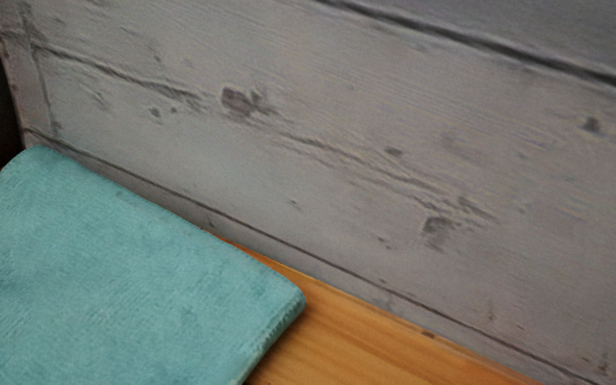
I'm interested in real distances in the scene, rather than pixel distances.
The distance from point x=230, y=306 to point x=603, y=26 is 5.9 in.
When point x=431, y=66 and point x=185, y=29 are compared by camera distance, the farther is point x=185, y=29.
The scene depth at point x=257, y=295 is 9.6 in.
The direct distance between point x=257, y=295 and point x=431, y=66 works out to 4.2 in.
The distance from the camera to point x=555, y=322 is 8.4 in.
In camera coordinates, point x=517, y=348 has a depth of 9.0 in.
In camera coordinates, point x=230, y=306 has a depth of 9.5 in.
